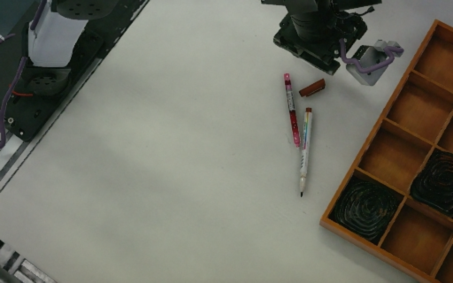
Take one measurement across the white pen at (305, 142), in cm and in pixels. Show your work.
True size ≈ 13.5 cm
Opposite edges: (301, 197), (309, 108)
Size in pixels = √((309 − 301)² + (197 − 108)²) = 89 px
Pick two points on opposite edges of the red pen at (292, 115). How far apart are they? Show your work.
True size ≈ 12.2 cm
Opposite edges: (286, 73), (298, 151)
Size in pixels = √((298 − 286)² + (151 − 73)²) = 79 px
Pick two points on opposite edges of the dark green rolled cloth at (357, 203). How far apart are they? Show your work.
True size ≈ 7.6 cm
Opposite edges: (341, 194), (387, 221)
Size in pixels = √((387 − 341)² + (221 − 194)²) = 53 px
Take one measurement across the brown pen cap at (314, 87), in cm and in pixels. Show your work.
True size ≈ 4.1 cm
Opposite edges: (300, 95), (324, 83)
Size in pixels = √((324 − 300)² + (95 − 83)²) = 27 px
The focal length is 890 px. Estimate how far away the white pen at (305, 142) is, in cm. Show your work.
Depth = focal length × true size / size in pixels = 890 × 13.5 / 89 = 135.0 cm
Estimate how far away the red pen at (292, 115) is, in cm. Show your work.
Depth = focal length × true size / size in pixels = 890 × 12.2 / 79 = 137.4 cm
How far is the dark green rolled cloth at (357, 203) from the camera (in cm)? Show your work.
Depth = focal length × true size / size in pixels = 890 × 7.6 / 53 = 127.6 cm
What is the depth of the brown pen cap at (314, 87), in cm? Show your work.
Depth = focal length × true size / size in pixels = 890 × 4.1 / 27 = 135.1 cm
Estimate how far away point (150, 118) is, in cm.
135.0
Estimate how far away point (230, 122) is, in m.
1.339
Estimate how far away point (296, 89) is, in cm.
134.6
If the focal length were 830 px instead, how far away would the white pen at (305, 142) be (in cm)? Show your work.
Depth = focal length × true size / size in pixels = 830 × 13.5 / 89 = 125.9 cm
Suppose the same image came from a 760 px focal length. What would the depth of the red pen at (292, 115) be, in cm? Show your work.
Depth = focal length × true size / size in pixels = 760 × 12.2 / 79 = 117.4 cm
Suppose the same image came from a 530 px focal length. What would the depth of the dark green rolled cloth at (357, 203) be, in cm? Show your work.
Depth = focal length × true size / size in pixels = 530 × 7.6 / 53 = 76.0 cm
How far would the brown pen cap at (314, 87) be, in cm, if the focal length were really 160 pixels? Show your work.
Depth = focal length × true size / size in pixels = 160 × 4.1 / 27 = 24.3 cm
